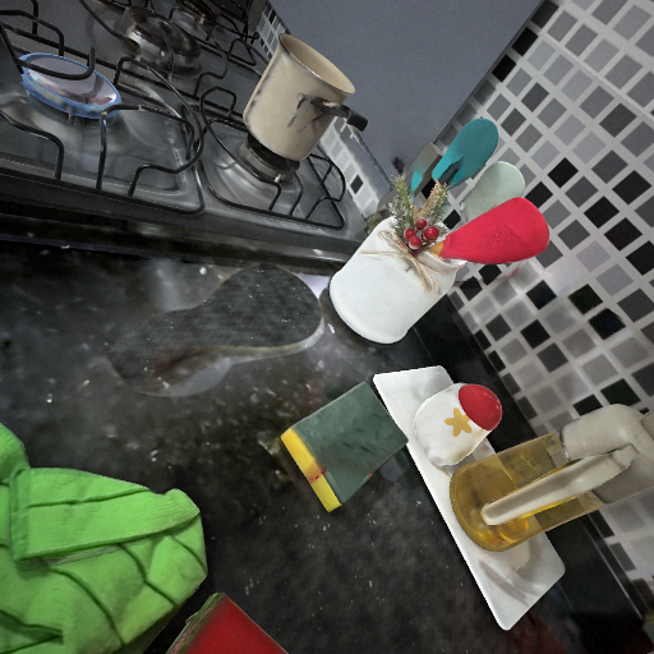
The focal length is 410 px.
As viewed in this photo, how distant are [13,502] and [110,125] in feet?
1.349

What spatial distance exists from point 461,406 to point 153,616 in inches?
12.19

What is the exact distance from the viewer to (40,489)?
23.7cm

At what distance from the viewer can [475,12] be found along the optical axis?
0.516 meters

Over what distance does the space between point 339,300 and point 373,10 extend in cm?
50.6

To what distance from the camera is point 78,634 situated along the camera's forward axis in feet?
0.674

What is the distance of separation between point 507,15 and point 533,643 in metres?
0.660

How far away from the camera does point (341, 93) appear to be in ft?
1.667

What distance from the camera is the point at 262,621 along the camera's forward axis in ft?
0.891

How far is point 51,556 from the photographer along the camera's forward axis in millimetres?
217

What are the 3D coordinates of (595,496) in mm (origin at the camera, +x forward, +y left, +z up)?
(327, -214, -135)

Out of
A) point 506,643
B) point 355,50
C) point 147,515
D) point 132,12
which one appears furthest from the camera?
point 355,50

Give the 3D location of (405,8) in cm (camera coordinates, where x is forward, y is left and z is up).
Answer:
(60.8, -11.6, 47.2)

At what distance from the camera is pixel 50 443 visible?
0.889 feet

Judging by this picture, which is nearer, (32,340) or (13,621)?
(13,621)

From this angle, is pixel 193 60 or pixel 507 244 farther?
pixel 193 60

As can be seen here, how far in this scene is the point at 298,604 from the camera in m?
0.289
